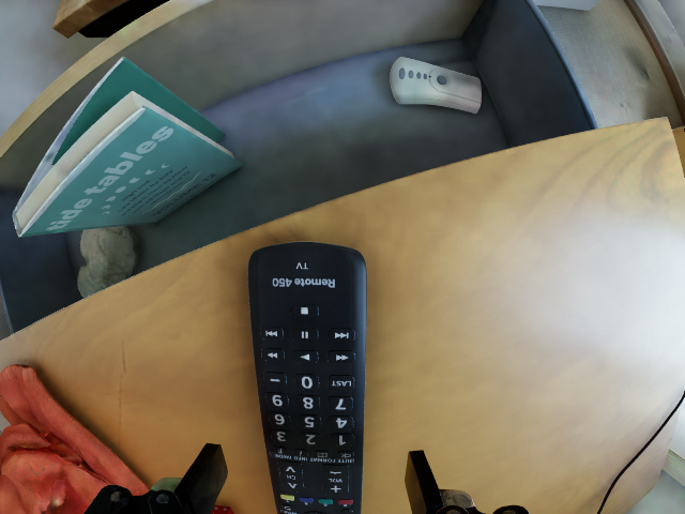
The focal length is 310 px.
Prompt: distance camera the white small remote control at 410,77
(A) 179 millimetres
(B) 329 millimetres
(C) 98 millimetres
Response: B

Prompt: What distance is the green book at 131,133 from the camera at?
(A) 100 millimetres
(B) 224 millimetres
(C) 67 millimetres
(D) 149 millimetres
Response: D

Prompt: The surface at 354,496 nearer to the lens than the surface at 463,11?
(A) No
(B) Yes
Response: B

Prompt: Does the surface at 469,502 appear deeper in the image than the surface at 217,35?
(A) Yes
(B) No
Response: B

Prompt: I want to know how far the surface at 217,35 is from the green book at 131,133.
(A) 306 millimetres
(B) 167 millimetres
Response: B

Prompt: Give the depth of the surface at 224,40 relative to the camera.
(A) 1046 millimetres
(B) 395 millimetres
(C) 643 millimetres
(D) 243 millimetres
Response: D

